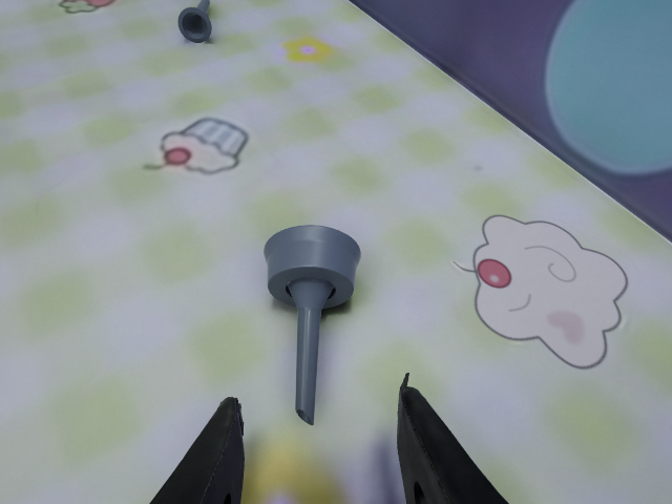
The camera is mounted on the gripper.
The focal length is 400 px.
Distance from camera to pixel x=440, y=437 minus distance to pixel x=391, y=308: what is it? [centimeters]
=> roughly -8.2cm
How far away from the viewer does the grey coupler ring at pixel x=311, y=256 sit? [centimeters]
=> roughly 13.1cm
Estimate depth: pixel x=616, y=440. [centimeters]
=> roughly 13.9cm
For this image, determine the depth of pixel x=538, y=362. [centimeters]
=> roughly 15.2cm
